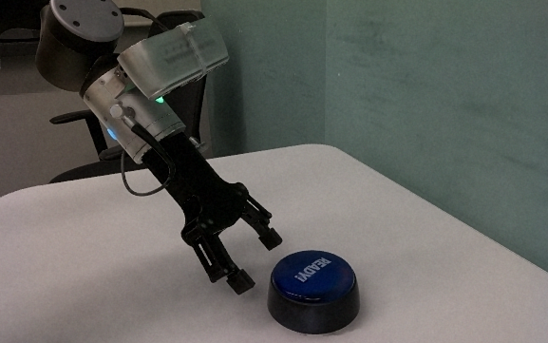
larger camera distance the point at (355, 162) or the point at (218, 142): the point at (218, 142)
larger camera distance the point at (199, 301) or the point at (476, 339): the point at (199, 301)
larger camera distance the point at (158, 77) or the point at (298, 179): the point at (298, 179)
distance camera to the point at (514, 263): 420 millimetres
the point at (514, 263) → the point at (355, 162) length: 334 millimetres
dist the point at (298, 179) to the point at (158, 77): 398 millimetres
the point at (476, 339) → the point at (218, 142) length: 1763 millimetres
